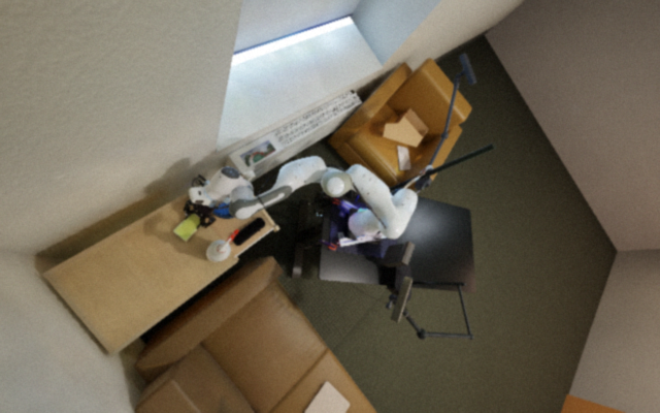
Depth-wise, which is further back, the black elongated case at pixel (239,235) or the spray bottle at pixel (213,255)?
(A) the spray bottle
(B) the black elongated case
(B)
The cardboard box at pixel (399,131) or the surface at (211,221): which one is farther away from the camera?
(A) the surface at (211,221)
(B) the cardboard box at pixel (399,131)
(B)
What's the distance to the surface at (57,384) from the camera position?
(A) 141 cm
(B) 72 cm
(B)
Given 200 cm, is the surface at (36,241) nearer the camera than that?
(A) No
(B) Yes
(B)
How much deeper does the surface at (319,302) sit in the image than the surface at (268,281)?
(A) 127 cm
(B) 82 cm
(B)
